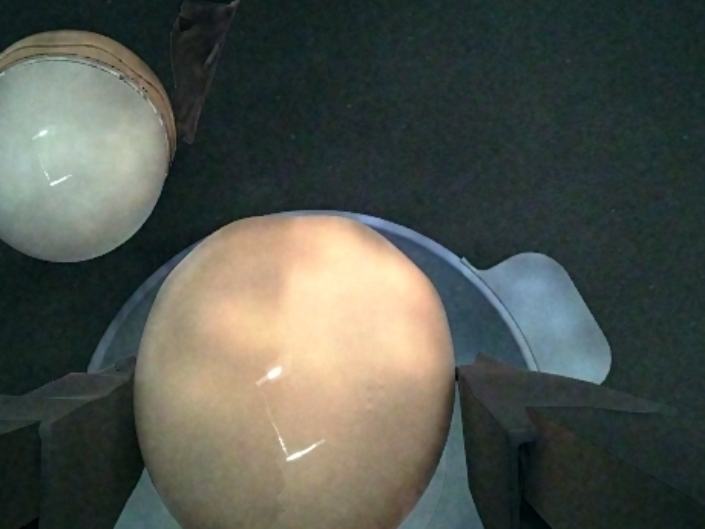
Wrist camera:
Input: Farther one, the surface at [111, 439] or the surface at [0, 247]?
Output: the surface at [0, 247]
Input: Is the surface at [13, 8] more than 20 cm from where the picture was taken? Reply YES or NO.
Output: YES
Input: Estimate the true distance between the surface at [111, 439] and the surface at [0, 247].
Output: 20.2 cm
